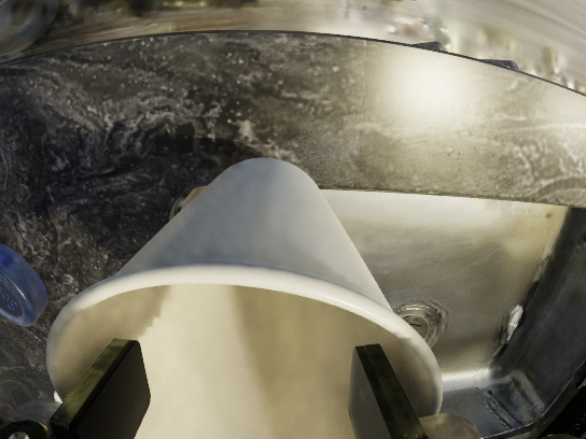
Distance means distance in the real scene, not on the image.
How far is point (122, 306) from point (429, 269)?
1.293 feet

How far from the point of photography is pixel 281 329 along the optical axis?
5.35 inches

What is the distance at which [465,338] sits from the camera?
0.470 m

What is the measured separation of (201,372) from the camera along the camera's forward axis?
4.35 inches

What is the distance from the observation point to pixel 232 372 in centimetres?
11.7

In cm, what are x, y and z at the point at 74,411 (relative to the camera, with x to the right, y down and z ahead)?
(-4.0, 3.6, 4.6)

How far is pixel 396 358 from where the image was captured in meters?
0.079

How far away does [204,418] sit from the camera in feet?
0.319

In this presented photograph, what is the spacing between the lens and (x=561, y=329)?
0.394 m

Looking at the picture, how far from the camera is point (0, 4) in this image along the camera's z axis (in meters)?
0.348

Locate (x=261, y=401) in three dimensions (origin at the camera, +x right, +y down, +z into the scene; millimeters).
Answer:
(-11, 65, 108)

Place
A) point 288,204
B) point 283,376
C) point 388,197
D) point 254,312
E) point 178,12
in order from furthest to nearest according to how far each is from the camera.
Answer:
1. point 178,12
2. point 388,197
3. point 254,312
4. point 283,376
5. point 288,204

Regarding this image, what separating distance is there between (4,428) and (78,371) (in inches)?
1.15

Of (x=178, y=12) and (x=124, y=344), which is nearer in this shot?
(x=124, y=344)

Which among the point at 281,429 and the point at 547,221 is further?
the point at 547,221

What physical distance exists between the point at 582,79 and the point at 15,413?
5.250 feet

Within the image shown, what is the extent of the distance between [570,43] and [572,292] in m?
1.107
